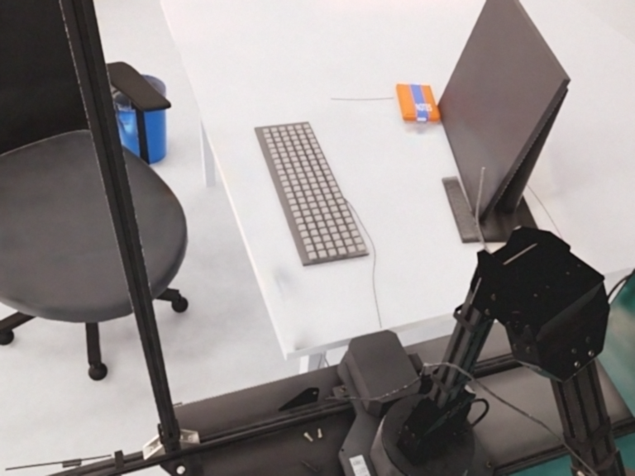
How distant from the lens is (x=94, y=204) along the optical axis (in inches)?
61.29

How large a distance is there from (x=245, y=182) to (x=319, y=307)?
0.361 metres

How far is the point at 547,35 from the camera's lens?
186.4 cm

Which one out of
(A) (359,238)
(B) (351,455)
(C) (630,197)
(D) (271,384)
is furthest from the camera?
(C) (630,197)

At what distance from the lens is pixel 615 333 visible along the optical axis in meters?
0.967

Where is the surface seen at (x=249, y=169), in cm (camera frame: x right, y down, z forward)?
(-14.9, -14.9, 131.2)

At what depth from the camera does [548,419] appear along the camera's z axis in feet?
3.055

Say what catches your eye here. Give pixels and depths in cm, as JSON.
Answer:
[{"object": "keyboard", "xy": [321, 234], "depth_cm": 117.4}, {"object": "orange packet", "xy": [421, 101], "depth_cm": 151.0}]

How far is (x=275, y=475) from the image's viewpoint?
84.0 cm

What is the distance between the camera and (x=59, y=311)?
52.79 inches

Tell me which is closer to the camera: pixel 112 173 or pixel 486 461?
pixel 112 173

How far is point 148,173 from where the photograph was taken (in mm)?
1658

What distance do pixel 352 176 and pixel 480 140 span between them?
28.2cm

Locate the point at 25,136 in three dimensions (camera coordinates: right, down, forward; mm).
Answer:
(-840, -291, 1725)

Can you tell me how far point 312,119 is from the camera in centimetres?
146.1

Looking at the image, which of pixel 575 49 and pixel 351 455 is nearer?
pixel 351 455

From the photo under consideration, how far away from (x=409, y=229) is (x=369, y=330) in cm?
27.1

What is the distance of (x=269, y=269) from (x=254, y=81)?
0.648m
